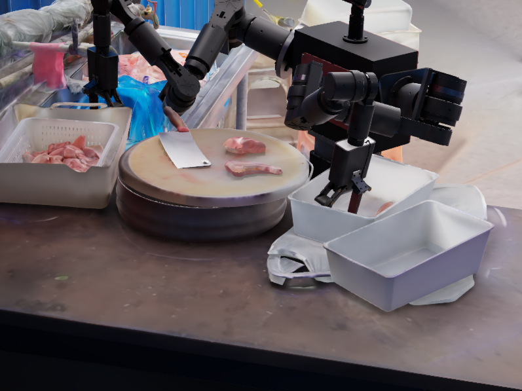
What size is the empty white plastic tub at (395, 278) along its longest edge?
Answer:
It measures roughly 35 centimeters.
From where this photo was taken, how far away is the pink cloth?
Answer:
The camera is 357 centimeters from the pink cloth.
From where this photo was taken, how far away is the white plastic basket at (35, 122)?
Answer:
That's 317 centimeters.
